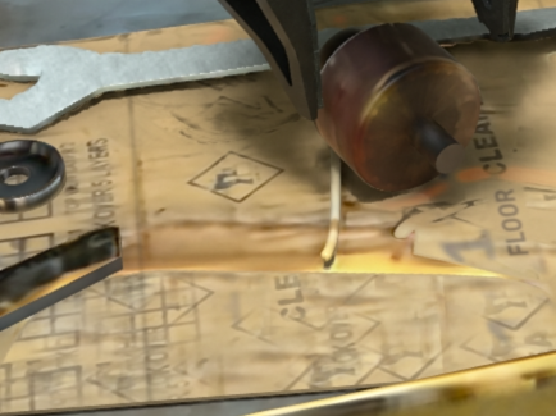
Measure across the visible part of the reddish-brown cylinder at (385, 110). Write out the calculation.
Actual span ≈ 6.1 cm
Edges: (340, 156), (445, 51)
Span in pixels = √((445 - 340)² + (156 - 51)²) = 148 px
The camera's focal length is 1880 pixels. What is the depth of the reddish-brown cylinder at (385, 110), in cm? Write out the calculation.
Depth = focal length · actual span / span in pixels = 1880 · 6.1 / 148 = 77.5 cm
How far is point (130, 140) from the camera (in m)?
0.829
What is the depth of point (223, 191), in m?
0.797
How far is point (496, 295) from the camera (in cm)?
74.0
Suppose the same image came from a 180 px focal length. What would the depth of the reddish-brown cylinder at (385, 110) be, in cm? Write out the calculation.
Depth = focal length · actual span / span in pixels = 180 · 6.1 / 148 = 7.4 cm
